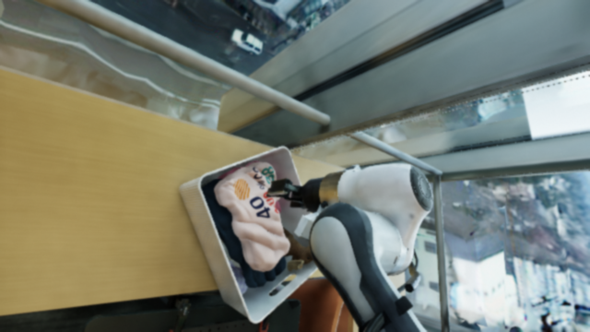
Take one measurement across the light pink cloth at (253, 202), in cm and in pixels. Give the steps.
Real span ≈ 25.4 cm
Opposite edges: (238, 169), (280, 258)
Span in the image = √((280 - 238)² + (258 - 169)²) = 98 px
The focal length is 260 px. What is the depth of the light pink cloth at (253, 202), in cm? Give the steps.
Distance = focal length · real span / span in the image = 260 · 25.4 / 98 = 67.4 cm
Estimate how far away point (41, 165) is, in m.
0.518
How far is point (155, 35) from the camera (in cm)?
52.2
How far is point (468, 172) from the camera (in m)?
1.415
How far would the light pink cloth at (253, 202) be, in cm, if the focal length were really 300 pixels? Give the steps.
Distance = focal length · real span / span in the image = 300 · 25.4 / 98 = 77.8 cm
